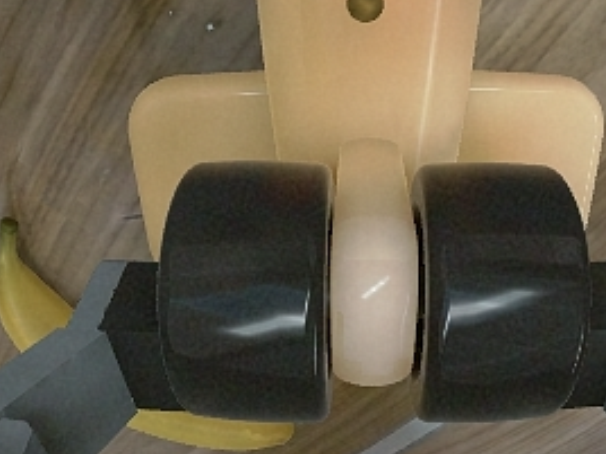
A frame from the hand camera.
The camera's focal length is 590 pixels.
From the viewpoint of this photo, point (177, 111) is 128 mm away.
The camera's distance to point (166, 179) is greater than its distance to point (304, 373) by 65 mm.
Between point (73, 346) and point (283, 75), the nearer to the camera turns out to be point (73, 346).
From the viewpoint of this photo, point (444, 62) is 106 mm away.
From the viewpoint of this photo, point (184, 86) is 126 mm away.
